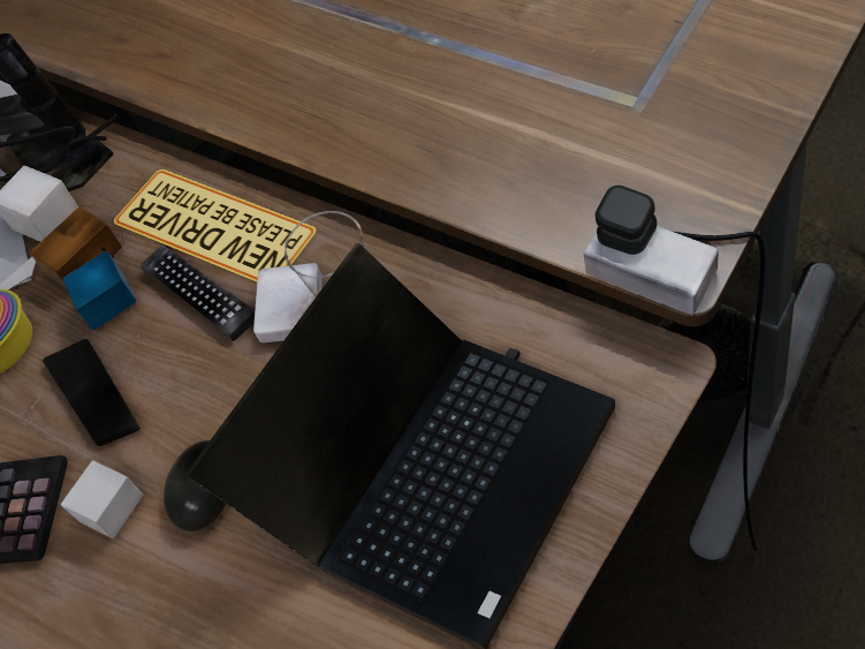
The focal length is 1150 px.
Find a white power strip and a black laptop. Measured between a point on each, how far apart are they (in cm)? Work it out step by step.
White power strip: at (678, 257), depth ≈ 131.7 cm
Black laptop: at (386, 394), depth ≈ 128.9 cm
Offset across the image ≈ 36.3 cm
Depth offset = 131.7 - 128.9 = 2.8 cm
Distance = sqrt(offset across the image^2 + depth offset^2) = sqrt(36.3^2 + 2.8^2) = 36.4 cm
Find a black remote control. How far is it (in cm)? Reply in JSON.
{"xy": [229, 321], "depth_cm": 141.1}
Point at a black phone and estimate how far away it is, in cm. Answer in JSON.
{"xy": [95, 408], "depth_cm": 135.6}
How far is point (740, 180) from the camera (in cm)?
143.7
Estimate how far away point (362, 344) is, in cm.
126.8
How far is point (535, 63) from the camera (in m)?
1.586
